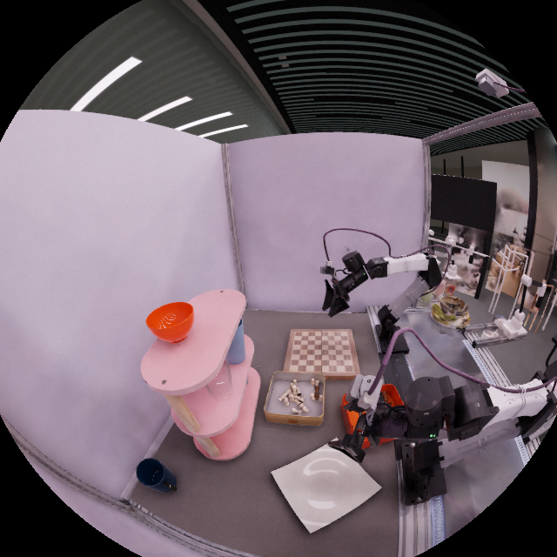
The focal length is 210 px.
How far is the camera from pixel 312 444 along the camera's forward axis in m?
0.484

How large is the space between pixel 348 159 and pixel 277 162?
0.352 m

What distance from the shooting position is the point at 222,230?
1.033 meters

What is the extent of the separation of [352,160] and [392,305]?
69.7cm

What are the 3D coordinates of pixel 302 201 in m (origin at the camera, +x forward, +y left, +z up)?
(1.014, -0.119, 0.384)

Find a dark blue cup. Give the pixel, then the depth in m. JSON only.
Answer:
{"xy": [152, 479], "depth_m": 0.332}

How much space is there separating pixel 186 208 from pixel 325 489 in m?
1.003

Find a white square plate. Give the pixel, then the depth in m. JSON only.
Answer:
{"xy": [315, 498], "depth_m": 0.320}

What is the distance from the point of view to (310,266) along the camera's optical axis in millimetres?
1142

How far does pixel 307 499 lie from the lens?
31.6cm

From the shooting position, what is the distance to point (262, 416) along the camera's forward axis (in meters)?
0.592

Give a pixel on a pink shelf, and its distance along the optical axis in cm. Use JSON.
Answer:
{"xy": [184, 365], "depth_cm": 35.4}

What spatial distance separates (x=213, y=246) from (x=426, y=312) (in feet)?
3.982

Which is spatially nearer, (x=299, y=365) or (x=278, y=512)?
(x=278, y=512)

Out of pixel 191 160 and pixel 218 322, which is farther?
pixel 191 160

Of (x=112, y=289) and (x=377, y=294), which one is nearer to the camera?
(x=112, y=289)

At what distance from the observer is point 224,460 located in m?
0.439

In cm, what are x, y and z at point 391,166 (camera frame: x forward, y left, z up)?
(84.8, -55.3, 54.9)

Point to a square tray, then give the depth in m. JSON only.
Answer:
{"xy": [283, 416], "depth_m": 0.542}

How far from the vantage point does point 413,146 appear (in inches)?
30.49

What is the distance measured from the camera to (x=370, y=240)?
1.019 meters

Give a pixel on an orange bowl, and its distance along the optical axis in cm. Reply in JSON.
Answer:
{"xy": [162, 322], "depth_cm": 44.3}
